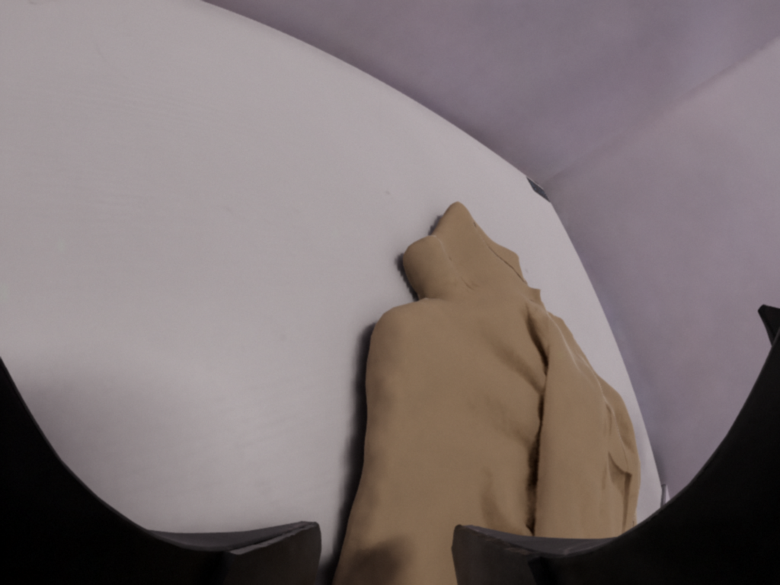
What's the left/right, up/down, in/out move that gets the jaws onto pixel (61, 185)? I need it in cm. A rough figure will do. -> Shift 12 cm to the left, 10 cm up and 2 cm forward.
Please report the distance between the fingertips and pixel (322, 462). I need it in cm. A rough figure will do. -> 4 cm.
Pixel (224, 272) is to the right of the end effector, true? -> no
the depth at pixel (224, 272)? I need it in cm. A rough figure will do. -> 13 cm, roughly.
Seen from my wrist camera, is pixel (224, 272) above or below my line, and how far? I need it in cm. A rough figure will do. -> Jog 7 cm up.
